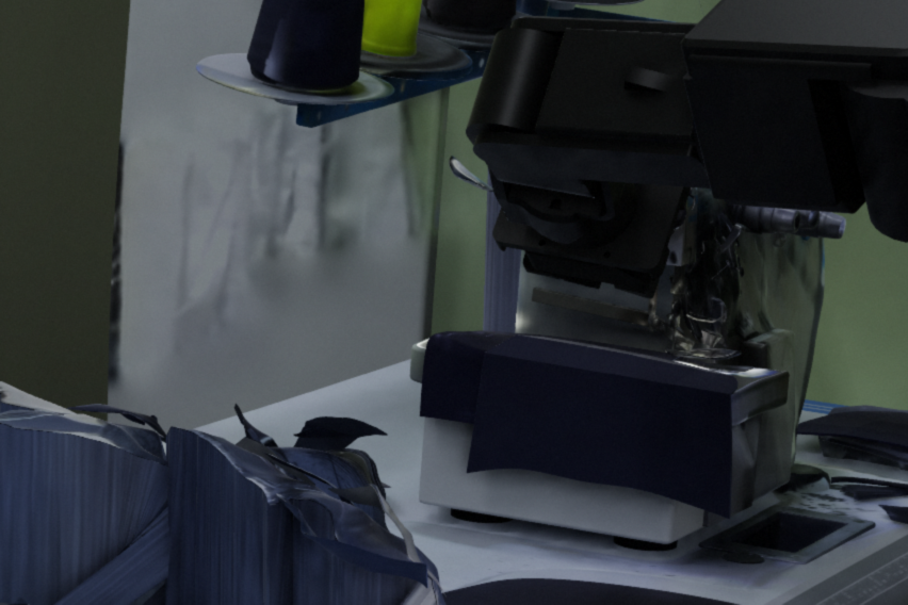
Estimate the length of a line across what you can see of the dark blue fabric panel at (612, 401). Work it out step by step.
Actual size ≈ 8.6 cm
Edge pixels: (598, 483), (622, 350)
Size in pixels = √((622 − 598)² + (483 − 350)²) = 135 px
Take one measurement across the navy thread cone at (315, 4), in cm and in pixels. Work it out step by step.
Actual size ≈ 6.7 cm
Edge pixels: (262, 1), (364, 8)
Size in pixels = √((364 − 262)² + (8 − 1)²) = 102 px
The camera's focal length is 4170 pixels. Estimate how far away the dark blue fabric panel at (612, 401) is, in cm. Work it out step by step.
Depth = focal length × actual size / size in pixels = 4170 × 8.6 / 135 = 265.6 cm
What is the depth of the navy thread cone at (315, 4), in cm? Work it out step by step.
Depth = focal length × actual size / size in pixels = 4170 × 6.7 / 102 = 273.9 cm
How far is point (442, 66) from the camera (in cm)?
286.0
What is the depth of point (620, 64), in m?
2.206
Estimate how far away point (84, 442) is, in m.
2.302
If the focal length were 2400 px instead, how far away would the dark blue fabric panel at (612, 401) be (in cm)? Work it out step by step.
Depth = focal length × actual size / size in pixels = 2400 × 8.6 / 135 = 152.9 cm
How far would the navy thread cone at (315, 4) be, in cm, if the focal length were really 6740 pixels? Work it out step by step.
Depth = focal length × actual size / size in pixels = 6740 × 6.7 / 102 = 442.7 cm
